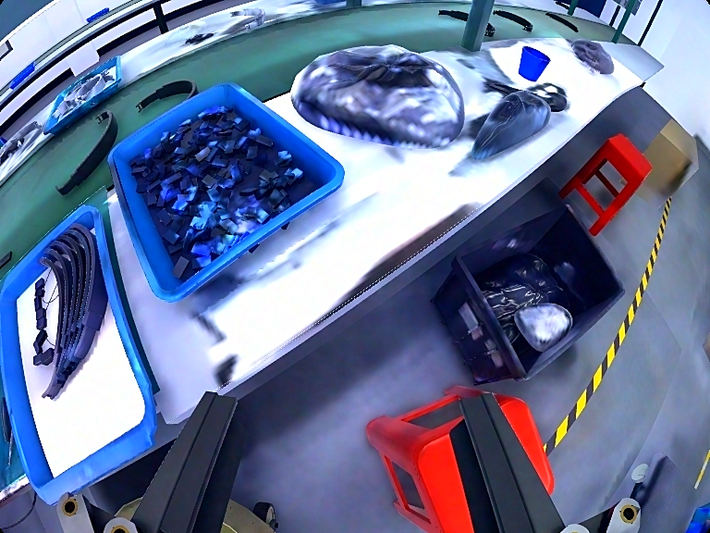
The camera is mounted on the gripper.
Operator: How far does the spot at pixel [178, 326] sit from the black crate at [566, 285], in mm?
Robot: 1391 millimeters
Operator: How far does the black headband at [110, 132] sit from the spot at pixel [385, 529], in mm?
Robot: 1369 millimeters
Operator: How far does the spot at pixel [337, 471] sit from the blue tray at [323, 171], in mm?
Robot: 964 millimeters
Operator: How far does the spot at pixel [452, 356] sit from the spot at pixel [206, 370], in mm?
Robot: 971 millimeters
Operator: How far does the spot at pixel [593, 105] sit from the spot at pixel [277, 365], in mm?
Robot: 1332 millimeters
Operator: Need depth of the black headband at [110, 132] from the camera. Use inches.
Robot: 17.0 inches
